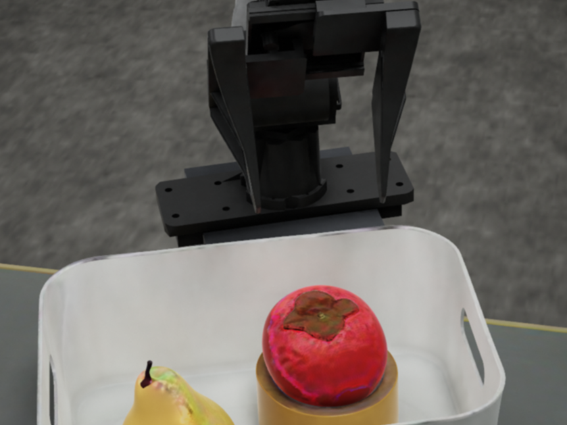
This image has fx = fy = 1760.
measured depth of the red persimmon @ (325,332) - 110.2 centimeters.
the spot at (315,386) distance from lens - 110.1 centimeters.
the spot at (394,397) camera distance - 113.4 centimeters.
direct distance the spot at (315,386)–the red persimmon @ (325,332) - 3.4 centimeters.
